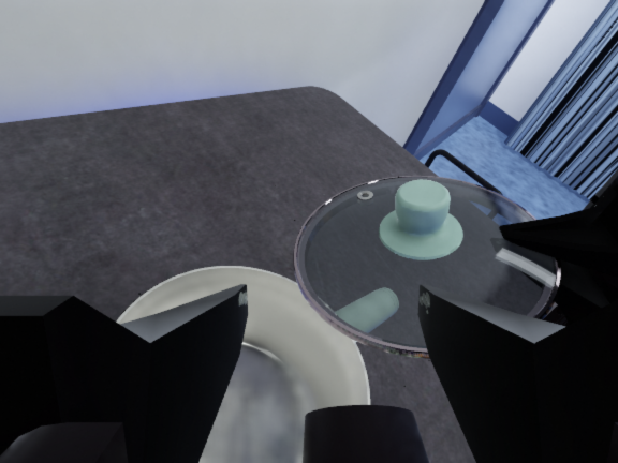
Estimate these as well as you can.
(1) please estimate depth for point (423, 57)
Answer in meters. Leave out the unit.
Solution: 1.111
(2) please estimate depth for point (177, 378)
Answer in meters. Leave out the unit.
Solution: 0.082
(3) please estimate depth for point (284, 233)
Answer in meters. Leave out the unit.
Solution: 0.539
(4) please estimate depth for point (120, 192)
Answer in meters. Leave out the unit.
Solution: 0.501
